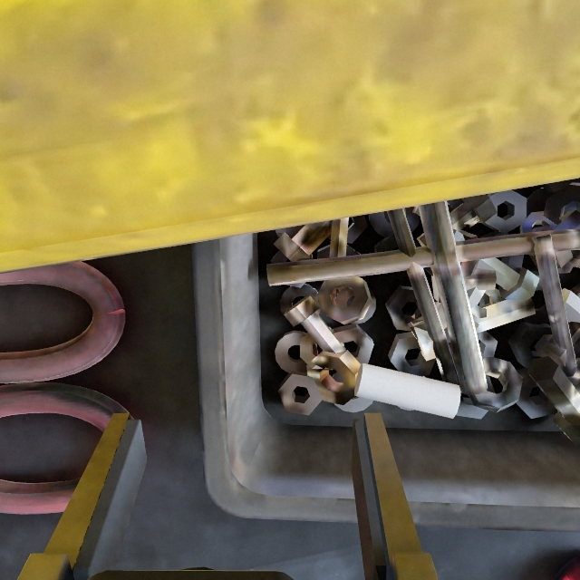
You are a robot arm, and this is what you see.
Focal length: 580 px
**How far off is the spot at pixel 394,223 from whoever took this picture?**
8.0 inches

**I need to know: is the spot at pixel 52,209 nearer the camera than the red handled tin snips at pixel 56,394 is?**
Yes

**Does the long metal pin at pixel 389,262 fall at a range of less than 19 inches from the camera?**
Yes

**Depth to the spot at pixel 554,214, please.**
8.4 inches

